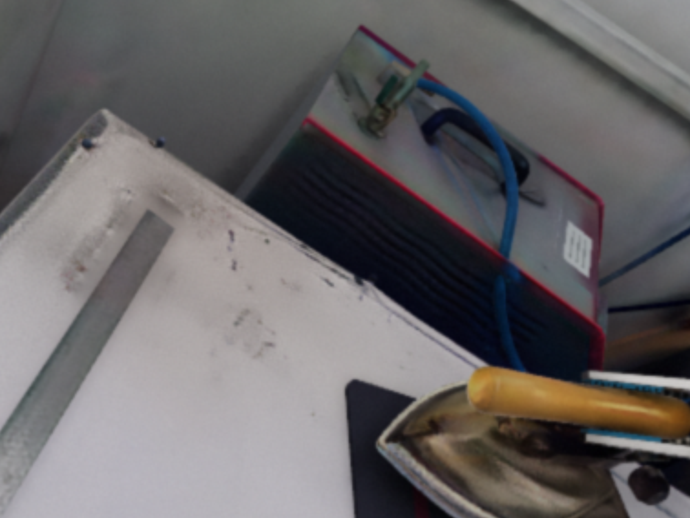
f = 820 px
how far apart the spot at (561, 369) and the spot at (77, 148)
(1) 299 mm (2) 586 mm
(2)

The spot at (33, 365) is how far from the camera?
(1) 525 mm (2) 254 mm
(1)

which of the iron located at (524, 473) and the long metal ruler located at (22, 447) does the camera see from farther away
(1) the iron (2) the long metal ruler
(1)

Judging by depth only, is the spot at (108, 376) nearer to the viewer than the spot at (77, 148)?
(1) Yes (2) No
(1)

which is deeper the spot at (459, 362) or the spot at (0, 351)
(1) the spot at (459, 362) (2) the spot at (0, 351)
(1)

